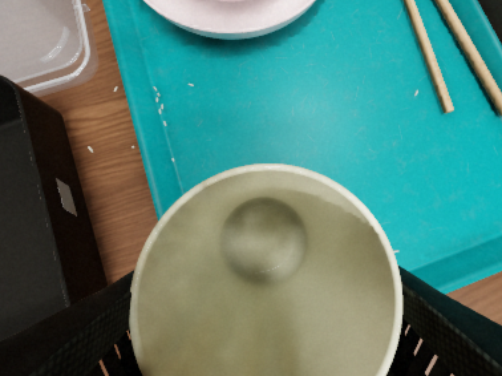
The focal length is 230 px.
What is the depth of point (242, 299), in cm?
11.7
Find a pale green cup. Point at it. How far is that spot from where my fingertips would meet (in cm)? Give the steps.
Where the fingertips would meet: pixel (268, 258), depth: about 9.7 cm
Pale green cup: pixel (308, 294), depth: about 11.0 cm
Ahead = object depth - fingertip depth = 11.0 - 9.7 = 1.3 cm
Right of the fingertips: about 2.0 cm
Down from the fingertips: about 2.3 cm
Distance = sqrt(ahead^2 + right^2 + down^2) = sqrt(1.3^2 + 2.0^2 + 2.3^2) = 3.3 cm
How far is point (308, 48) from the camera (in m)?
0.201
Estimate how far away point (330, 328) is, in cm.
8.5
